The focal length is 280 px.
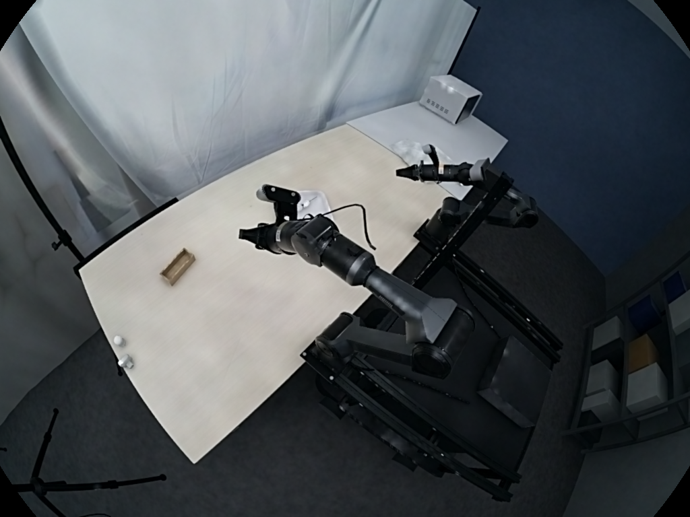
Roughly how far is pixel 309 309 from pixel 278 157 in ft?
2.314

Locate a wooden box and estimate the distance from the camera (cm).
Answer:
(185, 262), 73.6 cm

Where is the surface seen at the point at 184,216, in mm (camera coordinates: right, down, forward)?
(-564, -148, 859)

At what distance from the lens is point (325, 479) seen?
1.065m

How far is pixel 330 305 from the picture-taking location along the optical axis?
80.9 cm

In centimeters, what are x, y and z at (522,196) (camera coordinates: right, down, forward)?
(56.7, -19.7, 74.7)

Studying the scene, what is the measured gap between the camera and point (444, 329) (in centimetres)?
34.8

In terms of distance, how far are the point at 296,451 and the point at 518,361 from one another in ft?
3.551

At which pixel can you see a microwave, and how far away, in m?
(451, 90), 1.647 m

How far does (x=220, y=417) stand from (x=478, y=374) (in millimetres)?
788

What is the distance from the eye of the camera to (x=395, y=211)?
1104 millimetres

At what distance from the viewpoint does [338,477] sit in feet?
3.555

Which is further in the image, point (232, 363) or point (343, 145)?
point (343, 145)

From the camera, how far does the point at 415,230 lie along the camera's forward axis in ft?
3.507

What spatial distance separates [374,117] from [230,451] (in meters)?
2.016

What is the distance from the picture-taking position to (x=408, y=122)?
5.348 ft

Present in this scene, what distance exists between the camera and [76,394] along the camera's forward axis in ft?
2.936

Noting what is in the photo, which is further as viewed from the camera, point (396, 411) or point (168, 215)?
point (396, 411)

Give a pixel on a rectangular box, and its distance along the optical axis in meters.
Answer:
(521, 392), 0.707 meters

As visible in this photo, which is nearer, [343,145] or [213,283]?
[213,283]
